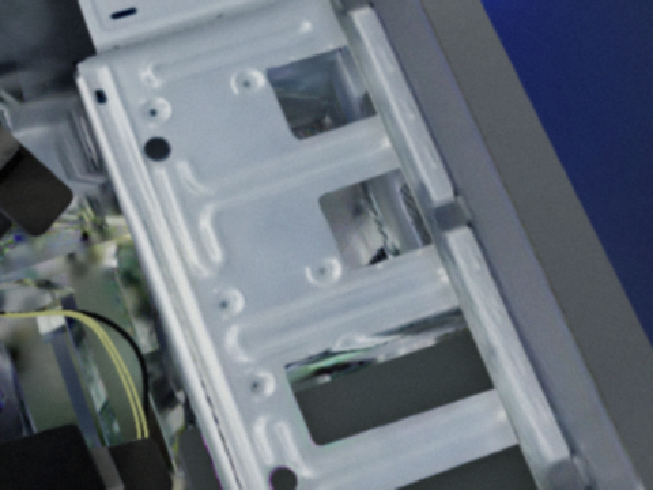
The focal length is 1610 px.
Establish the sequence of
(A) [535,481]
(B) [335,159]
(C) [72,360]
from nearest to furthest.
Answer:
(A) [535,481], (B) [335,159], (C) [72,360]

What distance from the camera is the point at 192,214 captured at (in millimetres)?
696

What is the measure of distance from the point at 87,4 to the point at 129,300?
0.166m

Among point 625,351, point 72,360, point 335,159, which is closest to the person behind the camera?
point 335,159

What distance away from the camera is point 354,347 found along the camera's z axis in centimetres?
68.5

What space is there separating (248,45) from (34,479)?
11.23 inches

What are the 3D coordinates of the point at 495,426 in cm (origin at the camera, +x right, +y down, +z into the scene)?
(7.1, 7.6, 67.2)

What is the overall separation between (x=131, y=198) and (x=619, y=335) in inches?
11.69

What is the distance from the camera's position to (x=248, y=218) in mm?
697

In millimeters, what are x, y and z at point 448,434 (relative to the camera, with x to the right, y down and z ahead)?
(51, 79, 669)

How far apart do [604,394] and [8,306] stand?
0.311 m

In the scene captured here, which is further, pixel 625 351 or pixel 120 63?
pixel 625 351

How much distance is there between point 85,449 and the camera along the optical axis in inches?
20.33

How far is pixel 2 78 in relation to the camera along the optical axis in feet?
2.652

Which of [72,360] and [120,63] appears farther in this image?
[72,360]

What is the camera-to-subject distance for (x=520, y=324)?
0.675 metres

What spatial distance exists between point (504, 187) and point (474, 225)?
23 mm

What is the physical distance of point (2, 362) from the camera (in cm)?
73.2

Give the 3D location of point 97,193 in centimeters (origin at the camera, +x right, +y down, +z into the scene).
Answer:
(-12.1, -2.7, 84.8)

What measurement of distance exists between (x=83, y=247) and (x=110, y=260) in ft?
0.077

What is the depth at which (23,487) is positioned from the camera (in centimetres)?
49.8

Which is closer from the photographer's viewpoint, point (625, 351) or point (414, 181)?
point (414, 181)

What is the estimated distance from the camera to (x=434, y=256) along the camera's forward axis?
698 millimetres
